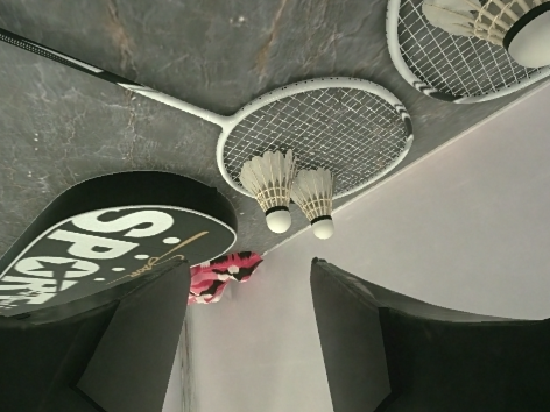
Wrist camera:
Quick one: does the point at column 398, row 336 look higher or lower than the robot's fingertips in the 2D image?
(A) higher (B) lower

(B) lower

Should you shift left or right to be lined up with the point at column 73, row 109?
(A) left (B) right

(A) left

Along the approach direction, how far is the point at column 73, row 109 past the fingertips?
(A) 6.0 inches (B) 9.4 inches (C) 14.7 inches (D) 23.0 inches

(A) 6.0 inches

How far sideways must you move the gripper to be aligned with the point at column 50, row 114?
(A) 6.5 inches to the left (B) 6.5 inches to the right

(A) 6.5 inches to the left

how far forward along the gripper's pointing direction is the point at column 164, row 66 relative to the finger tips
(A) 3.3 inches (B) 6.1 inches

(B) 6.1 inches

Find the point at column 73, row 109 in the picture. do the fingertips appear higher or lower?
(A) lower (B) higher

(A) lower

